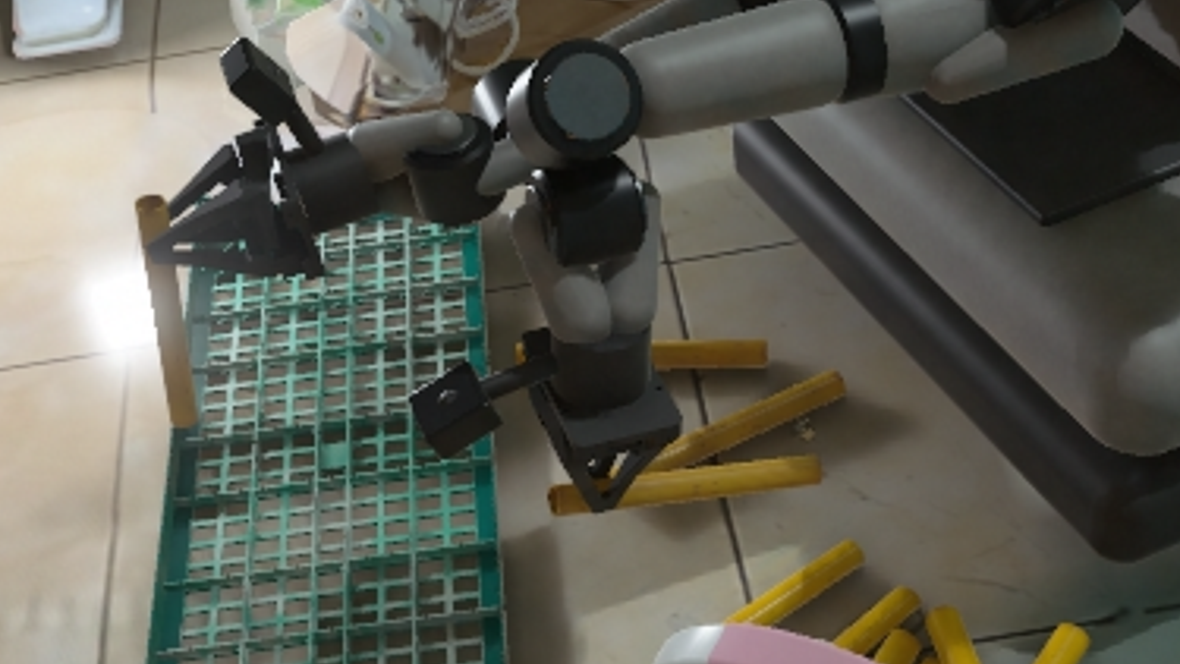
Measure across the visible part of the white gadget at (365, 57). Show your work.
True size: about 8.4 cm
Opposite edges: (321, 96), (396, 30)
Apparent size = sqrt((396 - 321)^2 + (96 - 30)^2) = 100 px
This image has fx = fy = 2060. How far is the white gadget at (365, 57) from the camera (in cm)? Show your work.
Depth = focal length * true size / apparent size = 2060 * 8.4 / 100 = 173.0 cm
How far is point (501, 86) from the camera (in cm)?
129.7
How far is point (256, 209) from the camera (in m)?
1.270
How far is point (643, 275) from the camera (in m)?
1.134
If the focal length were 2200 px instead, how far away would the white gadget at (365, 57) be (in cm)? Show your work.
Depth = focal length * true size / apparent size = 2200 * 8.4 / 100 = 184.8 cm
